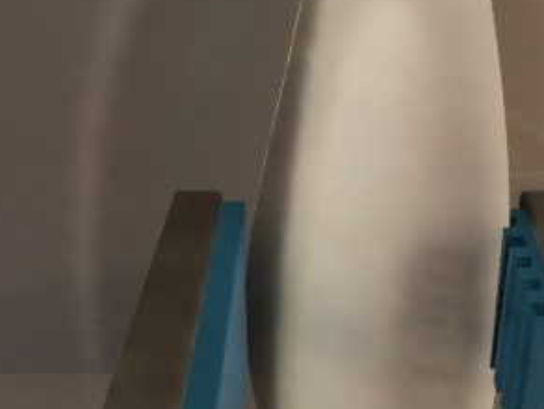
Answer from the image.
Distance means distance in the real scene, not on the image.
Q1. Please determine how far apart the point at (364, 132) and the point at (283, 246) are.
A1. 1.7 cm

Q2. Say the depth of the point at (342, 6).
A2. 8.8 cm

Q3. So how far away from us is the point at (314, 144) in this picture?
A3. 9.4 cm

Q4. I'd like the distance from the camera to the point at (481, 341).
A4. 10.5 cm

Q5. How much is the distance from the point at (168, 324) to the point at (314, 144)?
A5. 2.6 cm

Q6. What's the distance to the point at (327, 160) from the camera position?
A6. 9.5 cm

